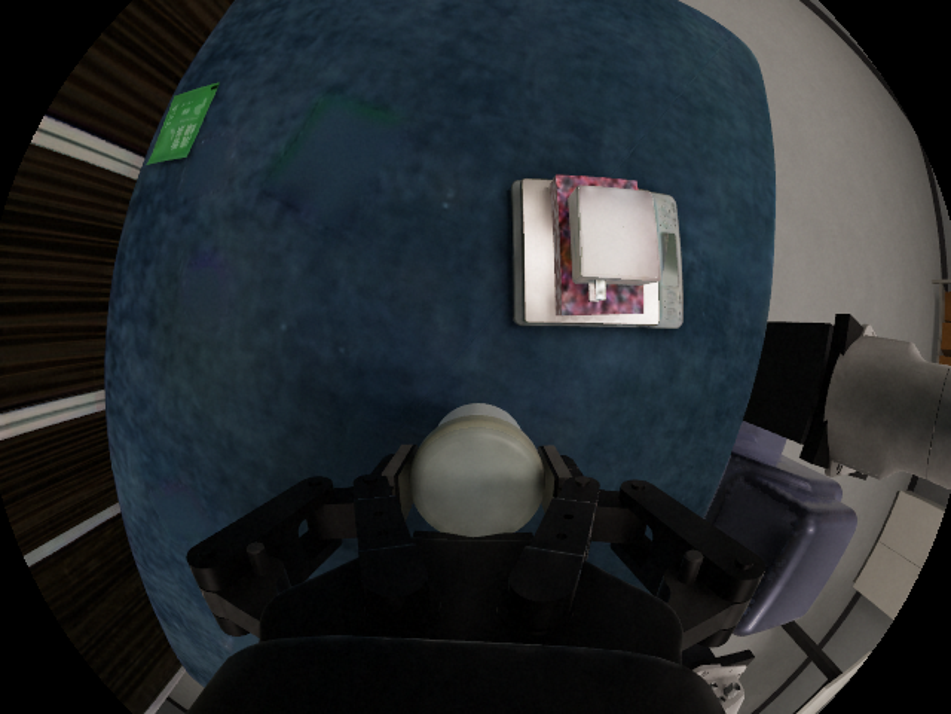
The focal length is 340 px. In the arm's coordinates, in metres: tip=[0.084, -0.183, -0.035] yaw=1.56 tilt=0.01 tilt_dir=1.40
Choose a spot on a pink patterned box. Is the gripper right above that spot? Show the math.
Pink patterned box: pixel (633, 295)
Where the gripper would land: (478, 445)
Offset right in the image ≈ 0.097 m
Offset up in the image ≈ 0.083 m
Image right, in the arm's axes = (cos(yaw), sin(yaw)) = (cos(1.56), sin(1.56)) = (0.011, 1.000)
Image up, in the arm's axes = (-sin(yaw), cos(yaw)) = (-1.000, 0.011)
Move = offset right × image right + offset up × image up = 0.097 × (0.011, 1.000) + 0.083 × (-1.000, 0.011) = (-0.082, 0.098) m
Target = tip + move = (0.084, -0.183) + (-0.082, 0.098) = (0.002, -0.085) m
Length of the move = √((-0.082)² + 0.098²) = 0.128 m
Lined up (within 0.02 m)? 0.128 ≥ 0.02, so no
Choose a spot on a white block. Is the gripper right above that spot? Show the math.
White block: pixel (624, 234)
Where the gripper would land: (478, 445)
Offset right in the image ≈ 0.081 m
Offset up in the image ≈ 0.115 m
Image right, in the arm's axes = (cos(yaw), sin(yaw)) = (cos(1.56), sin(1.56)) = (0.011, 1.000)
Image up, in the arm's axes = (-sin(yaw), cos(yaw)) = (-1.000, 0.011)
Move = offset right × image right + offset up × image up = 0.081 × (0.011, 1.000) + 0.115 × (-1.000, 0.011) = (-0.114, 0.082) m
Target = tip + move = (0.084, -0.183) + (-0.114, 0.082) = (-0.030, -0.101) m
Length of the move = √((-0.114)² + 0.082²) = 0.140 m
Lined up (within 0.02 m)? 0.140 ≥ 0.02, so no
